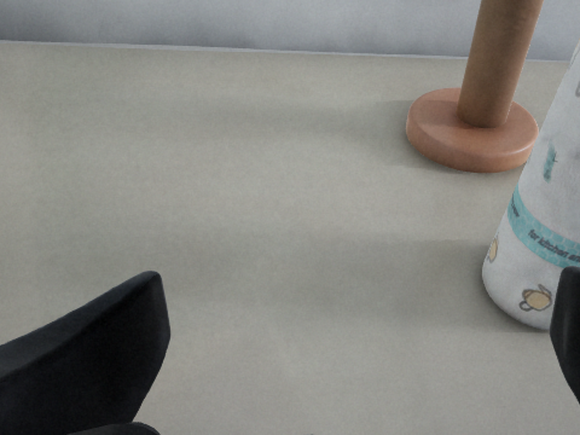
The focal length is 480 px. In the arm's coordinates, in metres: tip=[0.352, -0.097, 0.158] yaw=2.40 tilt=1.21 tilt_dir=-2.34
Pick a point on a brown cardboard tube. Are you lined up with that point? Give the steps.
Brown cardboard tube: pixel (485, 67)
Where the gripper would land if lowered straight down: below the image
Gap right in the image ≈ 0.124 m
Gap up in the image ≈ 0.329 m
Image right, in the arm's axes = (cos(yaw), sin(yaw)) = (cos(2.40), sin(2.40)) = (-0.737, 0.675)
Image up, in the arm's axes = (-sin(yaw), cos(yaw)) = (-0.675, -0.737)
Move = gap right × image right + gap up × image up = 0.124 × (-0.737, 0.675) + 0.329 × (-0.675, -0.737) = (-0.313, -0.159) m
New position = tip + move = (0.352, -0.097) + (-0.313, -0.159) = (0.039, -0.256) m
Distance to move = √((-0.313)² + (-0.159)²) = 0.351 m
Lined up (within 0.02 m)? 0.351 ≥ 0.02, so no
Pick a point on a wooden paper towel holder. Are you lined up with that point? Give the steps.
Wooden paper towel holder: pixel (508, 148)
Where the gripper would land if lowered straight down: below the image
Gap right in the image ≈ 0.154 m
Gap up in the image ≈ 0.294 m
Image right, in the arm's axes = (cos(yaw), sin(yaw)) = (cos(2.40), sin(2.40)) = (-0.737, 0.675)
Image up, in the arm's axes = (-sin(yaw), cos(yaw)) = (-0.675, -0.737)
Move = gap right × image right + gap up × image up = 0.154 × (-0.737, 0.675) + 0.294 × (-0.675, -0.737) = (-0.312, -0.113) m
New position = tip + move = (0.352, -0.097) + (-0.312, -0.113) = (0.040, -0.210) m
Distance to move = √((-0.312)² + (-0.113)²) = 0.332 m
Lined up (within 0.02 m)? 0.332 ≥ 0.02, so no
